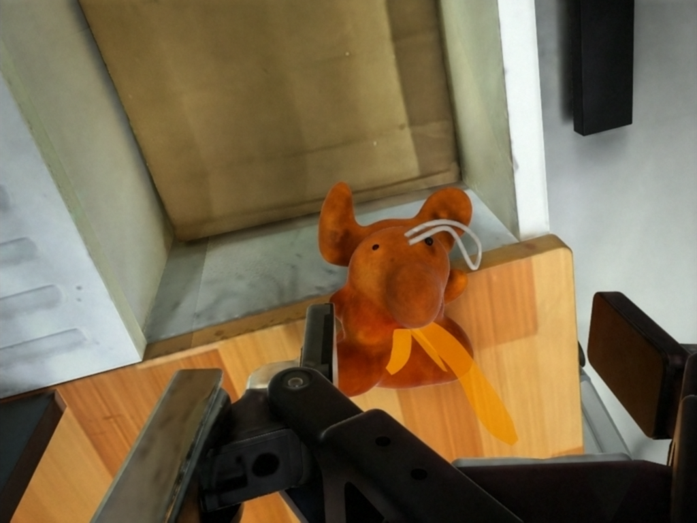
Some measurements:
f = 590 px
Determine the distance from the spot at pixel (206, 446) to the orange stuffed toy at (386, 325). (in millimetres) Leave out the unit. 97
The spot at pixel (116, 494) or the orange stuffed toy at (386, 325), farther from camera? orange stuffed toy at (386, 325)
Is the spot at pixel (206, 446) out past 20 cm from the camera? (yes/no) no
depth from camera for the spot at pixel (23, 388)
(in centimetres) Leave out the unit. 21.4
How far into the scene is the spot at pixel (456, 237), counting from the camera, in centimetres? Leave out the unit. 20.1
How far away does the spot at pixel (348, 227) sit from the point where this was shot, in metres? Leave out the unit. 0.211
